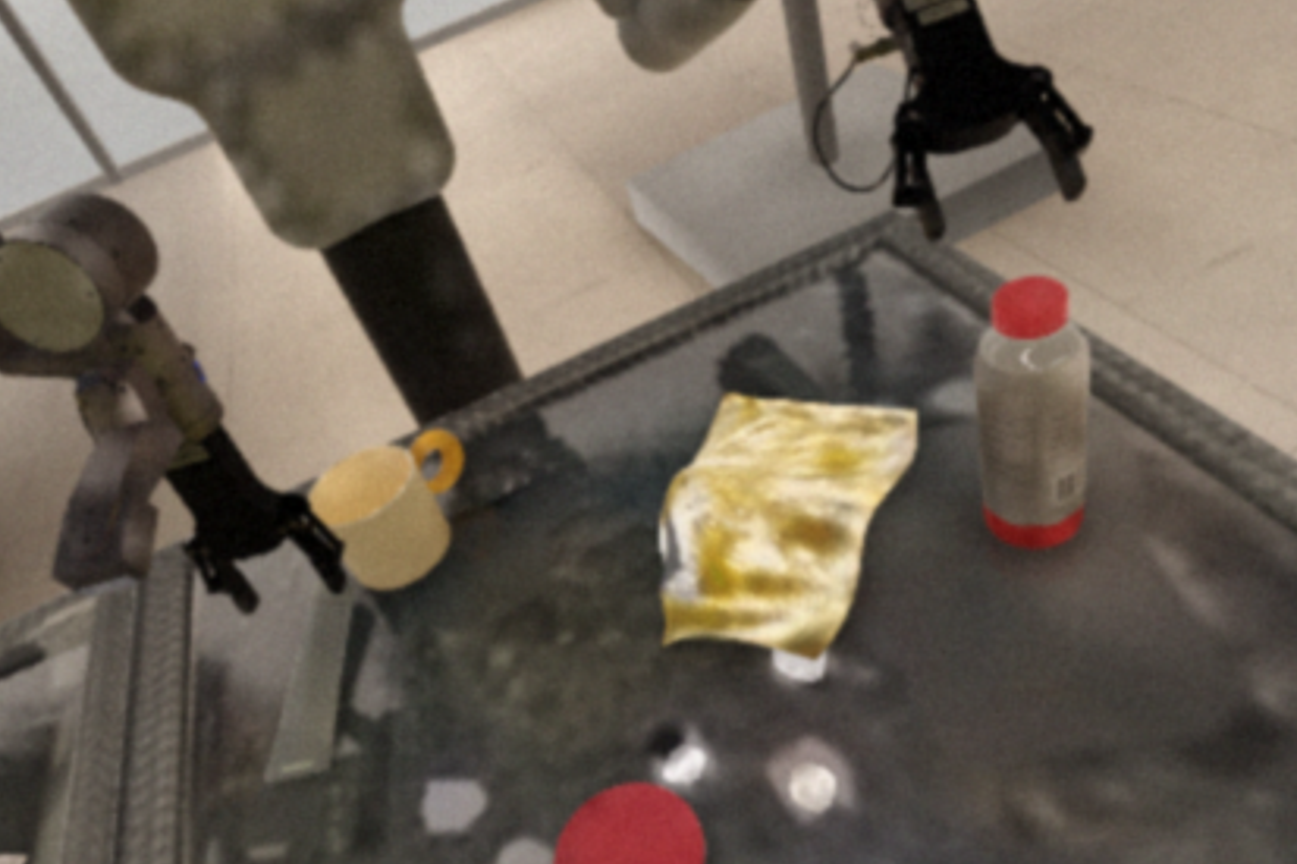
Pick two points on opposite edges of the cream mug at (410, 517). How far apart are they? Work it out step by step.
Physical size ≈ 11.2 cm
Endpoints: (367, 447), (438, 561)
Apparent size = sqrt((438 - 367)^2 + (561 - 447)^2) = 134 px
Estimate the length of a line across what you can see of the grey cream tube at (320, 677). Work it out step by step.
Physical size ≈ 13.7 cm
Endpoints: (295, 775), (340, 600)
Apparent size = sqrt((340 - 295)^2 + (775 - 600)^2) = 181 px
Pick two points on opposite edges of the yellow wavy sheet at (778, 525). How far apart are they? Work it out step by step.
Physical size ≈ 14.8 cm
Endpoints: (663, 513), (863, 534)
Apparent size = sqrt((863 - 663)^2 + (534 - 513)^2) = 201 px
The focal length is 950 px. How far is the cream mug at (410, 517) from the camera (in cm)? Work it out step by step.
Distance from the camera = focal length * physical size / apparent size = 950 * 11.2 / 134 = 79.4 cm
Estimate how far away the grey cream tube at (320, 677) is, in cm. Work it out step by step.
Distance from the camera = focal length * physical size / apparent size = 950 * 13.7 / 181 = 71.9 cm
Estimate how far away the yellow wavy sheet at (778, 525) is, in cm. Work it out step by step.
Distance from the camera = focal length * physical size / apparent size = 950 * 14.8 / 201 = 70.0 cm
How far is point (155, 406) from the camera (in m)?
0.569
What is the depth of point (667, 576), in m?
0.677
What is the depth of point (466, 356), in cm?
95.0
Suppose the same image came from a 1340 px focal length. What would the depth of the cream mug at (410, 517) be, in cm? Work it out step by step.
Distance from the camera = focal length * physical size / apparent size = 1340 * 11.2 / 134 = 112.0 cm
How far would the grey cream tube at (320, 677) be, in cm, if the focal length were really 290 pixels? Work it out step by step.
Distance from the camera = focal length * physical size / apparent size = 290 * 13.7 / 181 = 22.0 cm
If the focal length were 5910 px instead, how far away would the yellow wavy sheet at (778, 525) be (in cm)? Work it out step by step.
Distance from the camera = focal length * physical size / apparent size = 5910 * 14.8 / 201 = 435.2 cm
